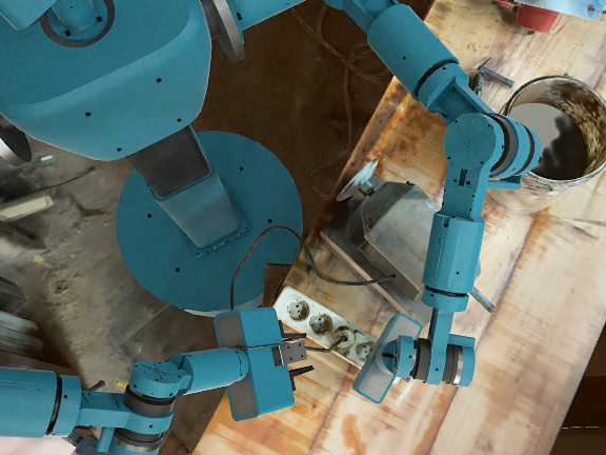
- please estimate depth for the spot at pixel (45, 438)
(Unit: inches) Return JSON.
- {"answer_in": 71.4}
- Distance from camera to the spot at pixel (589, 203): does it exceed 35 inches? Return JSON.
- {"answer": true}
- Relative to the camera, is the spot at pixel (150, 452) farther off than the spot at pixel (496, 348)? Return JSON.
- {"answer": false}
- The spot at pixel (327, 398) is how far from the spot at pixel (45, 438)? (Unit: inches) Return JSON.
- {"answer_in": 41.2}
